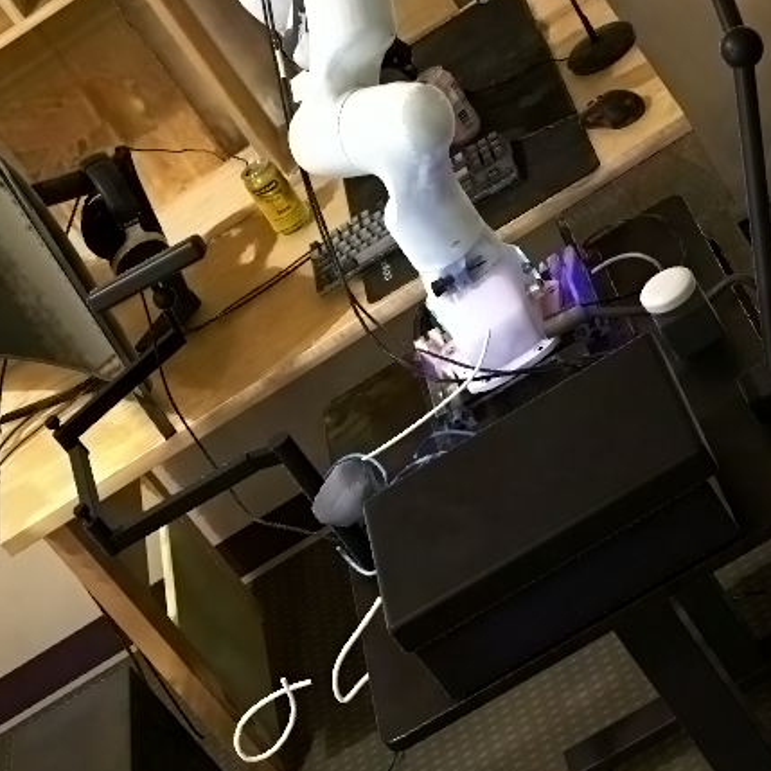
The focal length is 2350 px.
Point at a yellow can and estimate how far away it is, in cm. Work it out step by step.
Location: (256, 180)
Endpoints: (251, 162), (298, 229)
Span in pixels = sqrt((298 - 251)^2 + (229 - 162)^2) = 82 px
True span: about 13.2 cm
Depth = focal length * true span / span in pixels = 2350 * 13.2 / 82 = 378.3 cm
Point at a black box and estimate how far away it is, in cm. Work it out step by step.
Location: (635, 441)
Endpoints: (377, 581), (686, 400)
Span in pixels = sqrt((686 - 377)^2 + (581 - 400)^2) = 358 px
True span: about 40.9 cm
Depth = focal length * true span / span in pixels = 2350 * 40.9 / 358 = 268.5 cm
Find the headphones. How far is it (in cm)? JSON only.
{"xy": [121, 243], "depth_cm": 367.7}
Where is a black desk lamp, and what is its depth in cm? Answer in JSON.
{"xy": [606, 49], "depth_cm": 367.8}
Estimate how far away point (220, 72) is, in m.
3.935
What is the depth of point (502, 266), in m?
3.074
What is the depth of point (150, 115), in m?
4.124
